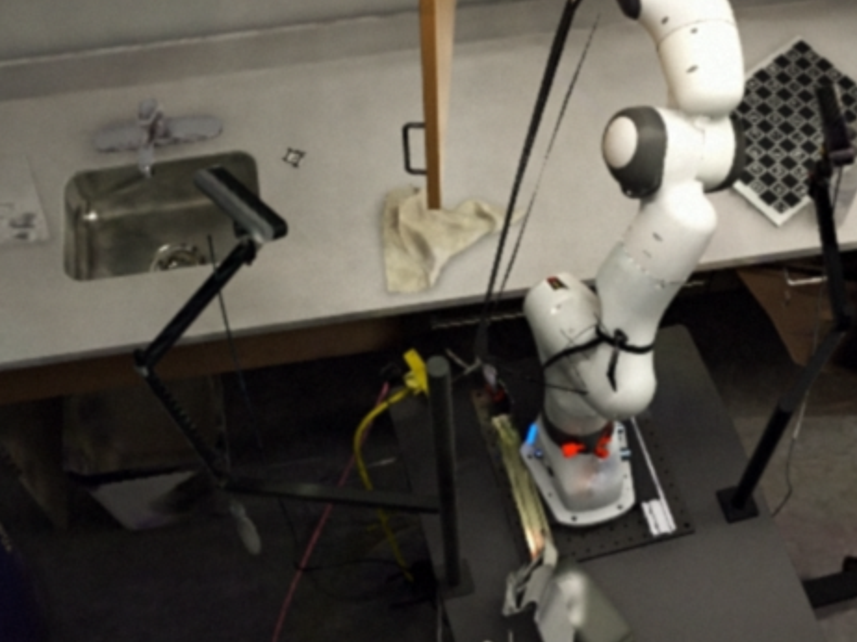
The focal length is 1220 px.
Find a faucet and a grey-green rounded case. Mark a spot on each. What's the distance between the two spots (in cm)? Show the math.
Faucet: pixel (184, 125), depth ≈ 244.2 cm
Grey-green rounded case: pixel (598, 641), depth ≈ 189.4 cm
Gap in the image plane ≈ 116.6 cm
Depth gap = 244.2 - 189.4 = 54.8 cm
Straight-line distance = √(gap in the image plane² + depth gap²) = √(116.6² + 54.8²) = 128.8 cm
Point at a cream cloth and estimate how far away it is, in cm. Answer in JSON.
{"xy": [412, 271], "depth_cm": 227.0}
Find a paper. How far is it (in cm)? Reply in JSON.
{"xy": [12, 210], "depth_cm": 235.4}
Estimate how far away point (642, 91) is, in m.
2.50
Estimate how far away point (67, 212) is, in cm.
243.2
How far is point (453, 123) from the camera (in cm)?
246.3
